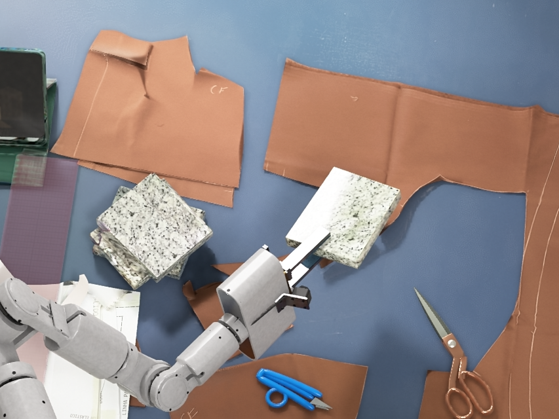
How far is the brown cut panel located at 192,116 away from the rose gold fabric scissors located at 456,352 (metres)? 0.57 meters
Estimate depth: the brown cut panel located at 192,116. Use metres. 3.06 meters
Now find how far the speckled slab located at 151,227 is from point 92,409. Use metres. 0.29 meters
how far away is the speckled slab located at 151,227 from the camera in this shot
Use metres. 2.90 meters
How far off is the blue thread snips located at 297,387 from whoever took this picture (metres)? 2.84 meters
